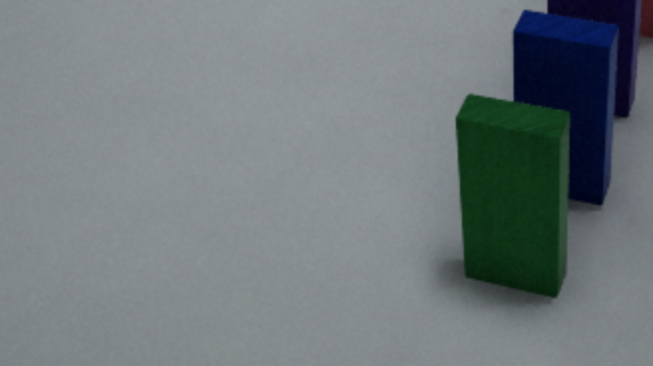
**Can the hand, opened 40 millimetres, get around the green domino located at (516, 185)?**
yes

